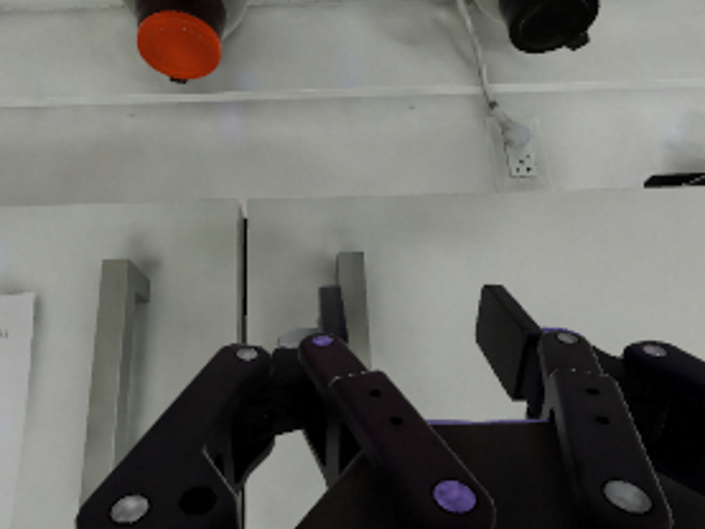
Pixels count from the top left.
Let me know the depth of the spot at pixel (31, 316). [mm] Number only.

231

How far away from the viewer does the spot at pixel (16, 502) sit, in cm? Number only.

20.7

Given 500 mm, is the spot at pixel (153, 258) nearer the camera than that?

Yes.

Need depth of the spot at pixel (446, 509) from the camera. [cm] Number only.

7.0

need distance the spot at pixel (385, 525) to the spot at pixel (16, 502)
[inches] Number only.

8.5

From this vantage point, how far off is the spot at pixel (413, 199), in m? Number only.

0.275

